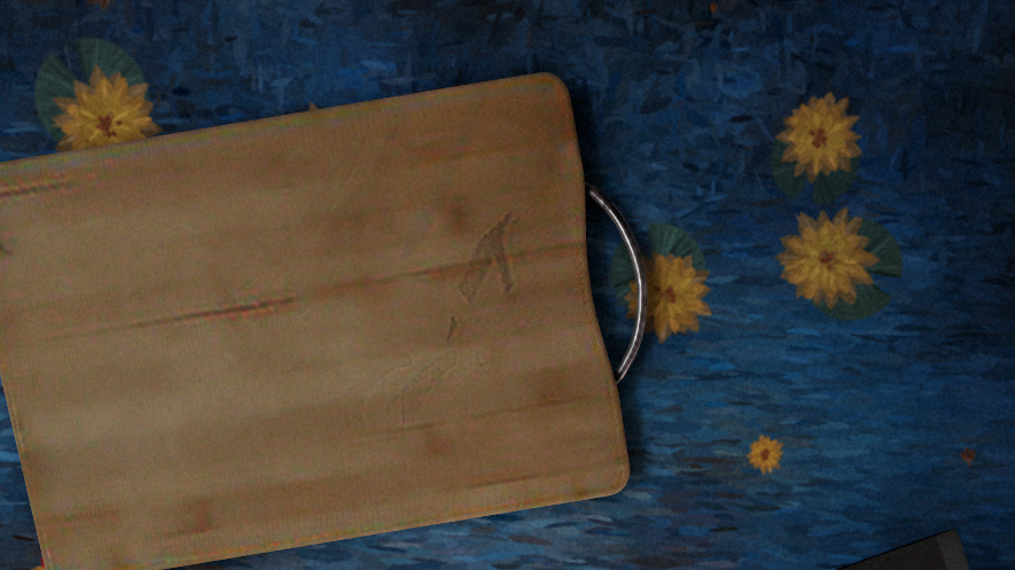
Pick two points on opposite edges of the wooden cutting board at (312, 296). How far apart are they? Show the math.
Actual span ≈ 23.4 cm
Opposite edges: (282, 114), (352, 537)
Span in the image = √((352 − 282)² + (537 − 114)²) = 429 px
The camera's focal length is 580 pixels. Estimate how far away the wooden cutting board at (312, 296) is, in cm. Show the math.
Depth = focal length × actual span / span in the image = 580 × 23.4 / 429 = 31.6 cm
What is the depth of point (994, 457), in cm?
34.1
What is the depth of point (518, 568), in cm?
34.4
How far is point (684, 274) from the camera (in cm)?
33.3
